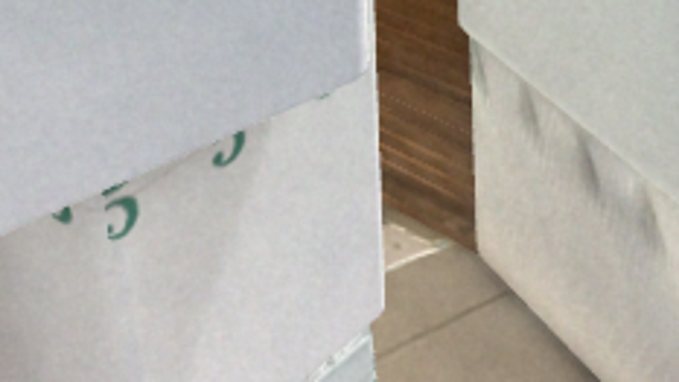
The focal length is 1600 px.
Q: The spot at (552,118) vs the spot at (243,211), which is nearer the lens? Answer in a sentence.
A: That's the spot at (243,211).
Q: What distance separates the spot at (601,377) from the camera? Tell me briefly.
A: Roughly 893 mm.
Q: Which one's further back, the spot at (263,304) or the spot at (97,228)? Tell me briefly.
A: The spot at (263,304).
